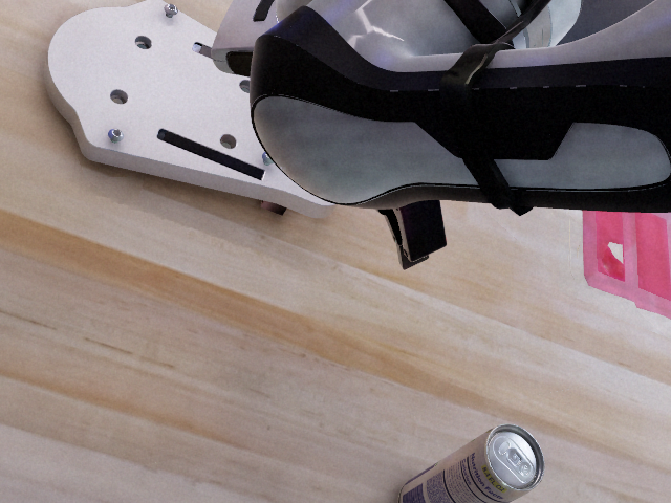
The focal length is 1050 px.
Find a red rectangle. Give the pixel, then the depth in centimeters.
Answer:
(661, 272), 114.0 centimeters

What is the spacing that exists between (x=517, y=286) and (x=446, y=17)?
1.997 ft

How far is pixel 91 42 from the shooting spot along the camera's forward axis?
91.5cm

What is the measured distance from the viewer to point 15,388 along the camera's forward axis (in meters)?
0.76

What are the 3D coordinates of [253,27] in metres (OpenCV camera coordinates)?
(-0.049, -0.133, 0.624)

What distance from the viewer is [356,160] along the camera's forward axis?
44.9 cm

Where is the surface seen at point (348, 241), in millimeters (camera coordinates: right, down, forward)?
(12, -9, 967)

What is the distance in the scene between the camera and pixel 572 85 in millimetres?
354

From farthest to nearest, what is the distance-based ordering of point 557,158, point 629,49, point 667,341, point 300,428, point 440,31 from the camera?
point 667,341 → point 300,428 → point 440,31 → point 557,158 → point 629,49

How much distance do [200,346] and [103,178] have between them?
0.17 metres

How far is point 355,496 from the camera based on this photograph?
0.84 meters

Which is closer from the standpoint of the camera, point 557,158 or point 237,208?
point 557,158

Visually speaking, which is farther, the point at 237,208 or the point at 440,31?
the point at 237,208

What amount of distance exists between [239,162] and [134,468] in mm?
279

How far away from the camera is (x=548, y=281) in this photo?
105.9 cm

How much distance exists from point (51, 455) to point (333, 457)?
0.739 ft

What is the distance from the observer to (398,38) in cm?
44.6

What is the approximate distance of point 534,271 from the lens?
1056 mm
